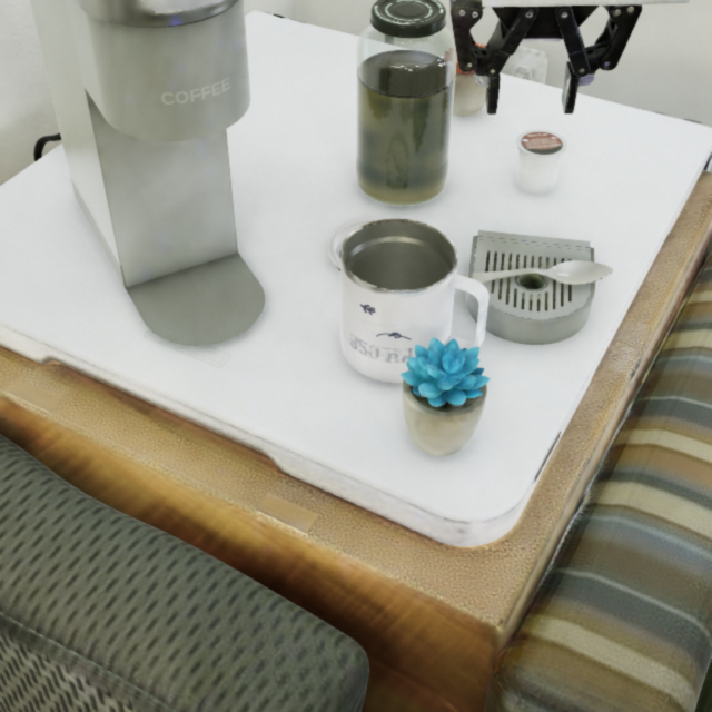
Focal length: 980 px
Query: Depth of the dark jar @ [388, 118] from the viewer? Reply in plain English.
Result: Around 34.8 inches.
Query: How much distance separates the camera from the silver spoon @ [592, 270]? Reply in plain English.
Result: About 32.9 inches.
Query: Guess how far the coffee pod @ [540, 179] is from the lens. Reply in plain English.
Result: Its depth is about 37.6 inches.
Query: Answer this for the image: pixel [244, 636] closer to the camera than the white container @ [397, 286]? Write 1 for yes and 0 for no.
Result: 1
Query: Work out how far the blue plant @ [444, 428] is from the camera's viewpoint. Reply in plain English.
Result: It's about 27.3 inches away.
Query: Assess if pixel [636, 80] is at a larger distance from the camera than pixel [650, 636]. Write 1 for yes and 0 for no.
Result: 1
